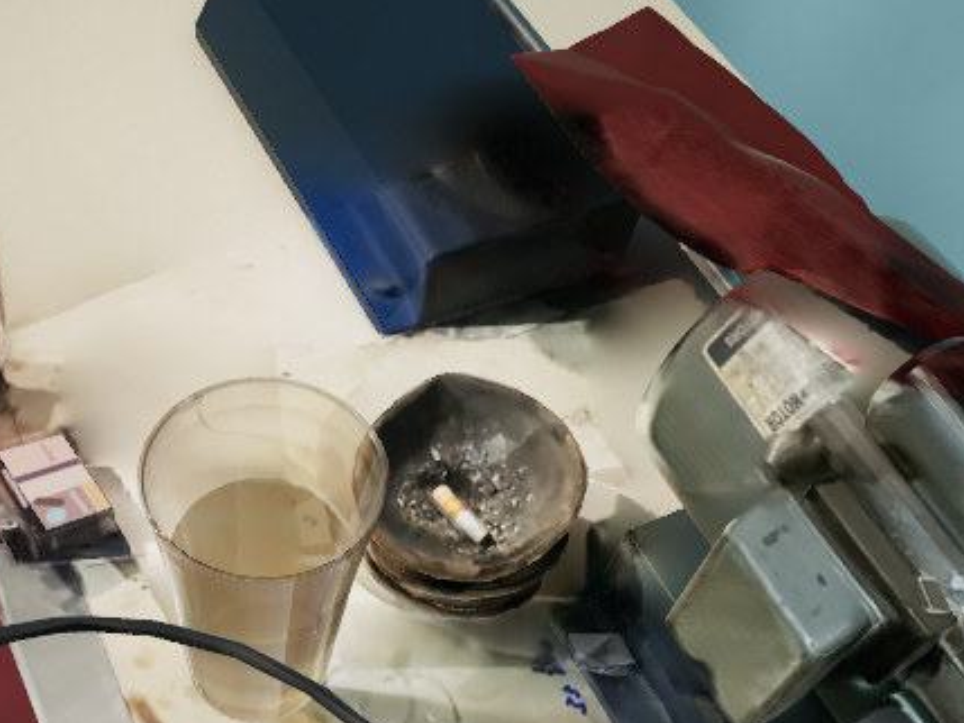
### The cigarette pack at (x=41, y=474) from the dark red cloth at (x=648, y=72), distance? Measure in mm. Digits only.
349

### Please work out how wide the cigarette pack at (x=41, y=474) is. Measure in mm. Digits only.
40

